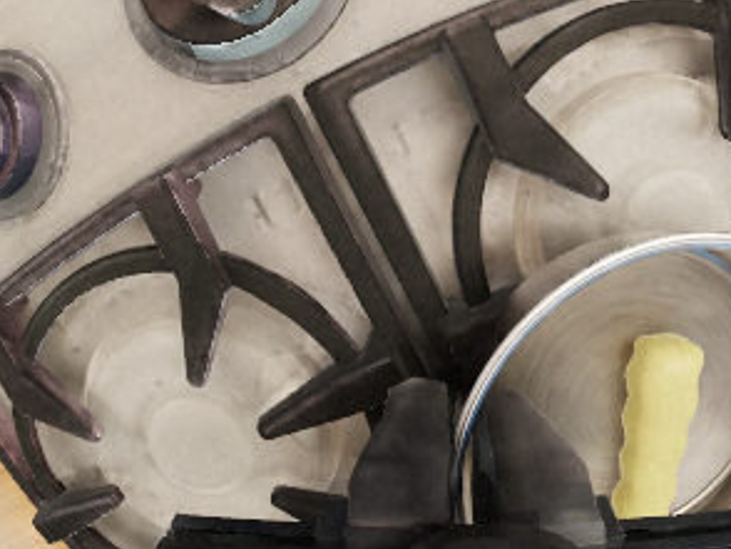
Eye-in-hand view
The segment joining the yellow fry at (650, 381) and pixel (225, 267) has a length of 99 mm.
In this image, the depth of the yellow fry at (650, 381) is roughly 113 mm.
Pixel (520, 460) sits 85 mm from the camera.
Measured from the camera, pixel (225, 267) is 131 mm away.
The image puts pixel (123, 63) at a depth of 134 mm.
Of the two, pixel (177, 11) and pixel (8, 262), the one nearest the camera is pixel (177, 11).
